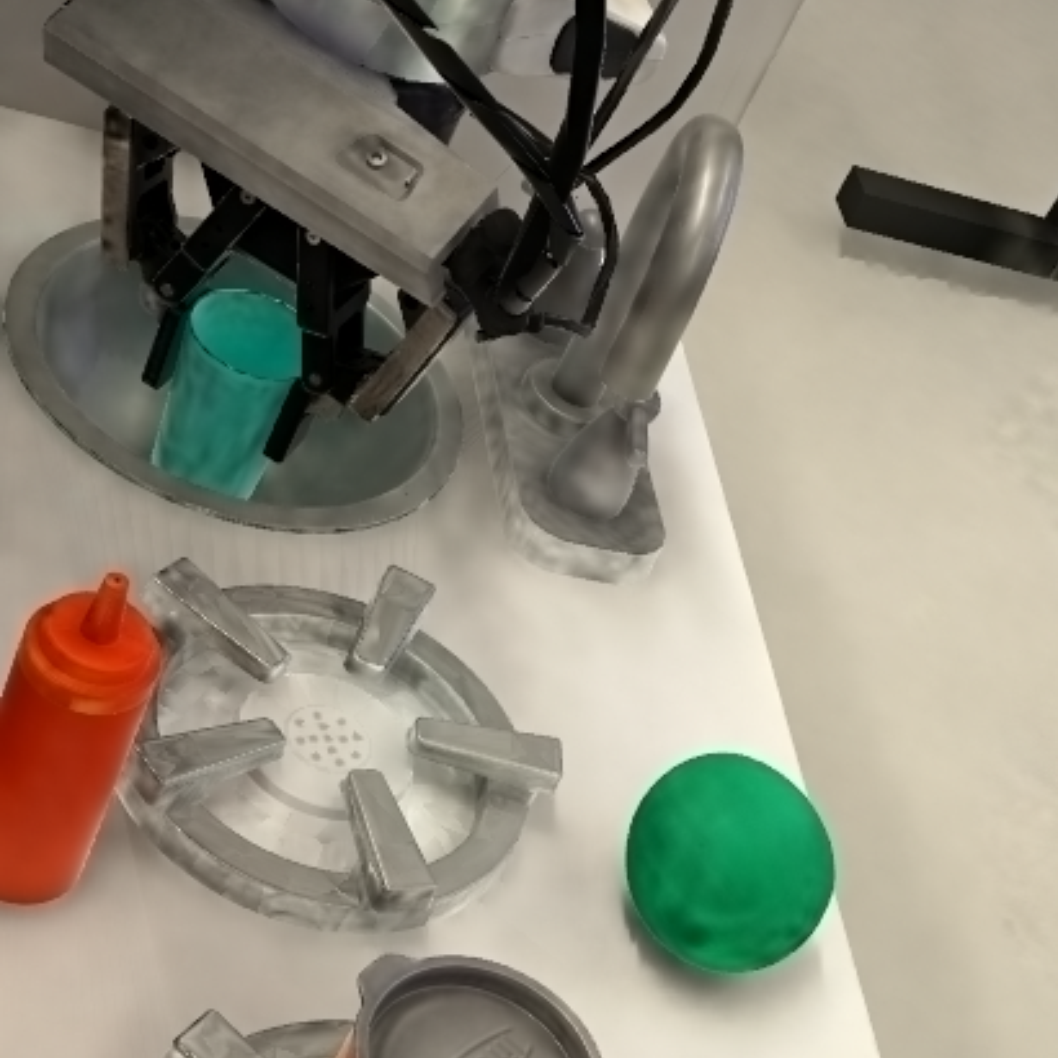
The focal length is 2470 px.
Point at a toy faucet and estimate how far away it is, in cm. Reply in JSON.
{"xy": [656, 298], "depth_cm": 79.4}
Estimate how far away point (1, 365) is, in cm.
82.6
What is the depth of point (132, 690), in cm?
63.0
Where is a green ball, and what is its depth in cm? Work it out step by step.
Pixel: (767, 888)
Opposite edges: (650, 787), (804, 941)
Apparent size = √((804 - 650)² + (941 - 787)²) = 218 px
True size ≈ 6.7 cm
Distance from the camera = focal length · true size / apparent size = 2470 · 6.7 / 218 = 75.9 cm
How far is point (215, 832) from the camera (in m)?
0.710
